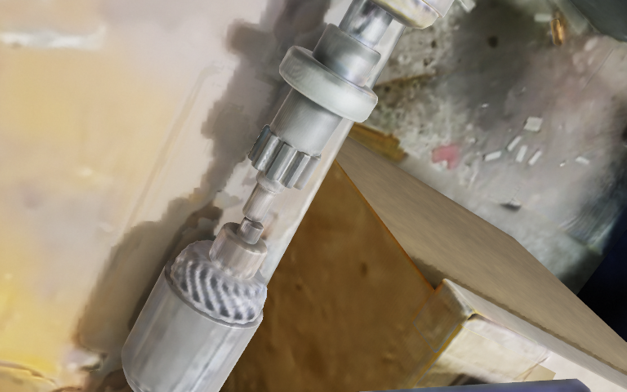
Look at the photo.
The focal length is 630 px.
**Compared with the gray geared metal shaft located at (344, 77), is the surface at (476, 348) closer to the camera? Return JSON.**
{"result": false}

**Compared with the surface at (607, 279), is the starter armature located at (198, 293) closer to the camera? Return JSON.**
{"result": true}

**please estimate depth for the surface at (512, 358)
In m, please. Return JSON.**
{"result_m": 0.41}

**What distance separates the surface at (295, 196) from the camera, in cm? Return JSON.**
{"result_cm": 31}

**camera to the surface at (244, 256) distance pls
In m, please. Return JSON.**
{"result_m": 0.27}

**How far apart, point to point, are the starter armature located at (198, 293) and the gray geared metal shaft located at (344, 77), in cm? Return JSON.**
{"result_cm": 11}

